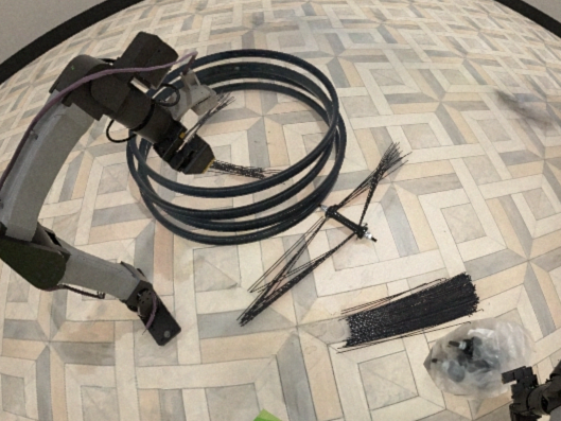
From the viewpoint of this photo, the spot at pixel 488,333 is 23 in away.
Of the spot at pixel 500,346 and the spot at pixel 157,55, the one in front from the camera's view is the spot at pixel 157,55.
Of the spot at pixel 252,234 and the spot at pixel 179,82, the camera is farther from the spot at pixel 179,82.
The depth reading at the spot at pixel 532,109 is 39 in.
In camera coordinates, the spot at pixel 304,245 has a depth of 29 in.
